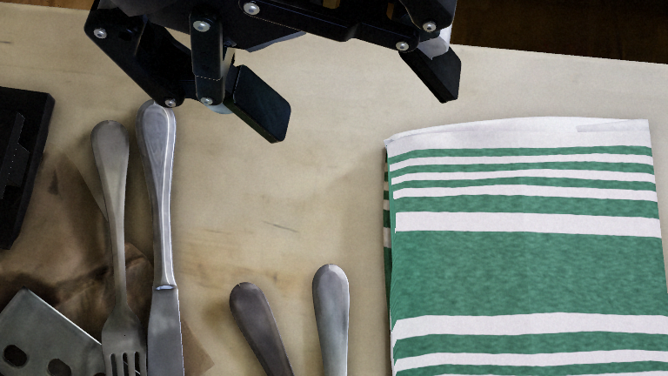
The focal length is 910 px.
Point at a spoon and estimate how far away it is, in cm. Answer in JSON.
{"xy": [243, 298], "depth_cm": 53.6}
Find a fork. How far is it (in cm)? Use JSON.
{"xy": [109, 144], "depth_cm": 56.8}
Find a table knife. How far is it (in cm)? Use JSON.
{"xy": [166, 332], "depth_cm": 53.5}
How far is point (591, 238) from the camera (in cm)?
53.1
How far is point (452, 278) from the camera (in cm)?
52.6
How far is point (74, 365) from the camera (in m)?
0.53
